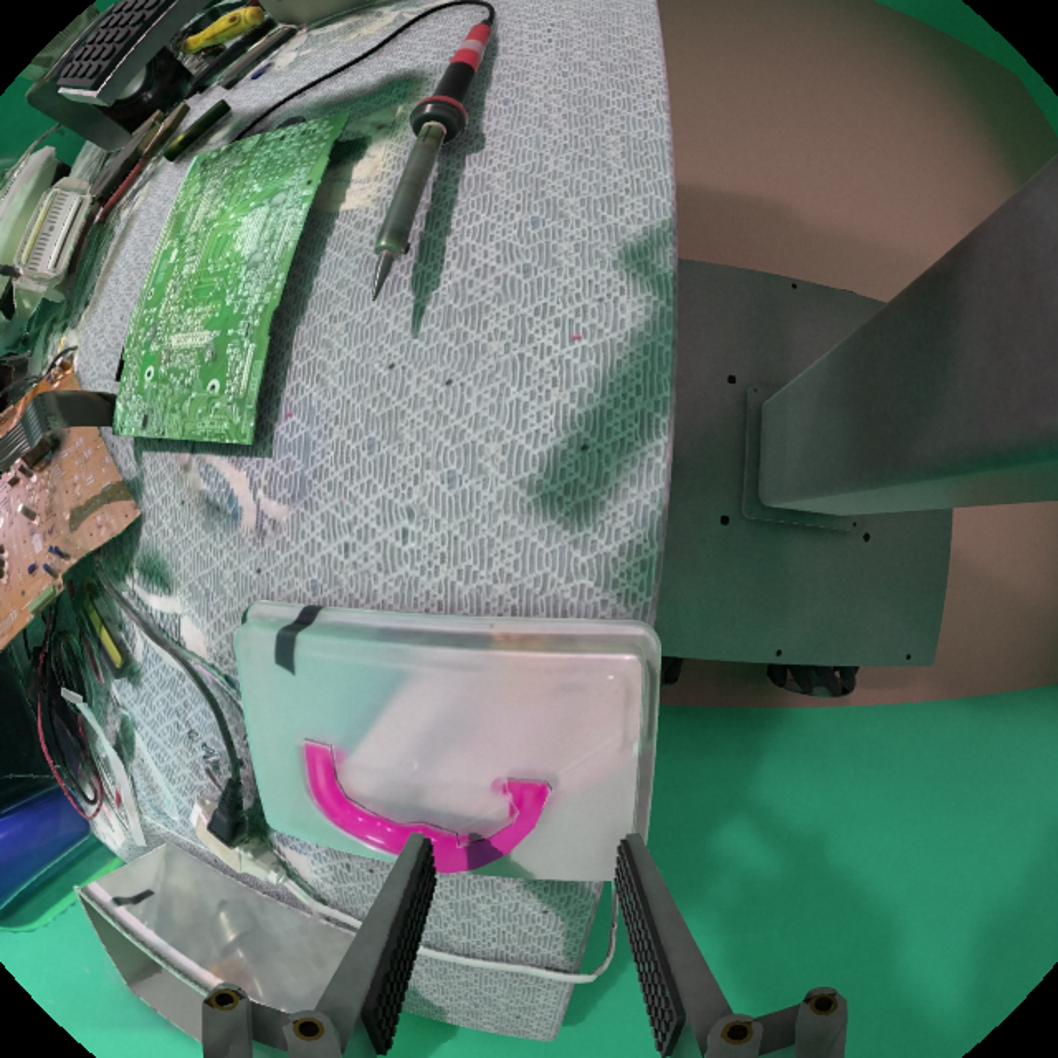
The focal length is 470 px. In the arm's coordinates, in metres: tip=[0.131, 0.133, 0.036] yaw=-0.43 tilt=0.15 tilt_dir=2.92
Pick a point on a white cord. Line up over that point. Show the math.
White cord: pixel (612, 929)
Going straight down, the gripper lands at: (532, 829)
Gap right in the image ≈ 0.037 m
Gap up in the image ≈ -0.113 m
Image right, in the arm's axes = (cos(yaw), sin(yaw)) = (cos(-0.43), sin(-0.43)) = (0.909, -0.417)
Image up, in the arm's axes = (-sin(yaw), cos(yaw)) = (0.417, 0.909)
Move = gap right * image right + gap up * image up = 0.037 * (0.909, -0.417) + (-0.113) * (0.417, 0.909) = (-0.013, -0.118) m
New position = tip + move = (0.131, 0.133) + (-0.013, -0.118) = (0.118, 0.015) m
Distance to move = sqrt((-0.013)^2 + (-0.118)^2) = 0.119 m
Lined up before the move (within 0.02 m)? 0.119 >= 0.02, so no
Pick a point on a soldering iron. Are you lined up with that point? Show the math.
Soldering iron: pixel (443, 106)
Going straight down, the gripper lands at: (532, 829)
Gap right in the image ≈ -0.041 m
Gap up in the image ≈ 0.297 m
Image right, in the arm's axes = (cos(yaw), sin(yaw)) = (cos(-0.43), sin(-0.43)) = (0.909, -0.417)
Image up, in the arm's axes = (-sin(yaw), cos(yaw)) = (0.417, 0.909)
Move = gap right * image right + gap up * image up = -0.041 * (0.909, -0.417) + 0.297 * (0.417, 0.909) = (0.087, 0.287) m
New position = tip + move = (0.131, 0.133) + (0.087, 0.287) = (0.218, 0.420) m
Distance to move = sqrt(0.087^2 + 0.287^2) = 0.300 m
Lined up (within 0.02 m)? 0.300 >= 0.02, so no
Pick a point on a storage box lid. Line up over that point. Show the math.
Storage box lid: pixel (430, 718)
Going straight down, the gripper lands at: (532, 829)
Gap right in the image ≈ -0.036 m
Gap up in the image ≈ 0.043 m
Image right, in the arm's axes = (cos(yaw), sin(yaw)) = (cos(-0.43), sin(-0.43)) = (0.909, -0.417)
Image up, in the arm's axes = (-sin(yaw), cos(yaw)) = (0.417, 0.909)
Move = gap right * image right + gap up * image up = -0.036 * (0.909, -0.417) + 0.043 * (0.417, 0.909) = (-0.015, 0.054) m
New position = tip + move = (0.131, 0.133) + (-0.015, 0.054) = (0.116, 0.187) m
Distance to move = sqrt((-0.015)^2 + 0.054^2) = 0.056 m
Lined up before the move (within 0.02 m)? 0.056 >= 0.02, so no
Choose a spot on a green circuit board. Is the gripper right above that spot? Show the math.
Green circuit board: pixel (192, 379)
Going straight down, the gripper lands at: (532, 829)
Gap right in the image ≈ -0.166 m
Gap up in the image ≈ 0.179 m
Image right, in the arm's axes = (cos(yaw), sin(yaw)) = (cos(-0.43), sin(-0.43)) = (0.909, -0.417)
Image up, in the arm's axes = (-sin(yaw), cos(yaw)) = (0.417, 0.909)
Move = gap right * image right + gap up * image up = -0.166 * (0.909, -0.417) + 0.179 * (0.417, 0.909) = (-0.076, 0.232) m
New position = tip + move = (0.131, 0.133) + (-0.076, 0.232) = (0.055, 0.365) m
Distance to move = sqrt((-0.076)^2 + 0.232^2) = 0.244 m
Lined up (within 0.02 m)? 0.244 >= 0.02, so no
